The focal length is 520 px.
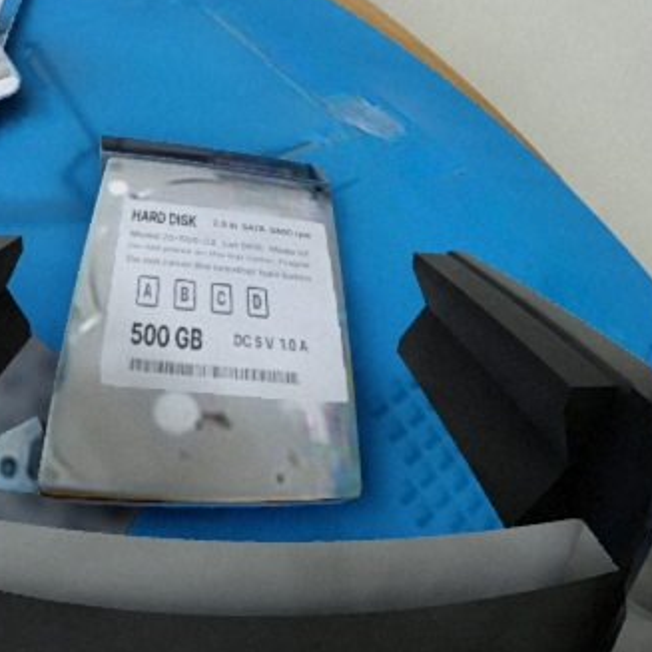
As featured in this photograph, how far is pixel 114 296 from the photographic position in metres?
0.12

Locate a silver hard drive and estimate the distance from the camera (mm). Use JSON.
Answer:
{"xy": [246, 278], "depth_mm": 133}

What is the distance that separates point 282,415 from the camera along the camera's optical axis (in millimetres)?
120

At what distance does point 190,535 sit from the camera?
0.363 feet

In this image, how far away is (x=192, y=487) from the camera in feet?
0.35

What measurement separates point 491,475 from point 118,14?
0.23m

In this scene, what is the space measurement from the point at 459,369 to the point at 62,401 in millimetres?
83

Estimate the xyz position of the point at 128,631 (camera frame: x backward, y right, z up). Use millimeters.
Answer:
(-19, -8, -14)

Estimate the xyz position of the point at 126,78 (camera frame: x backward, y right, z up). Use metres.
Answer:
(-0.170, -0.073, 0.095)

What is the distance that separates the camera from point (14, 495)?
0.10m

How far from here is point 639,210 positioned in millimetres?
282

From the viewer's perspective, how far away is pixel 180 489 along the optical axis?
10.4cm

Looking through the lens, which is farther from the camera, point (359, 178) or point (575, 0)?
point (575, 0)

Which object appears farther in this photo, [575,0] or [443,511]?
[575,0]

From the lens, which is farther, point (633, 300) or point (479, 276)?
point (633, 300)

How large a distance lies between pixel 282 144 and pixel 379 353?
0.274 ft

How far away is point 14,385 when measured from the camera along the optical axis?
10.9 centimetres

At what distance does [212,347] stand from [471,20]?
0.31 m
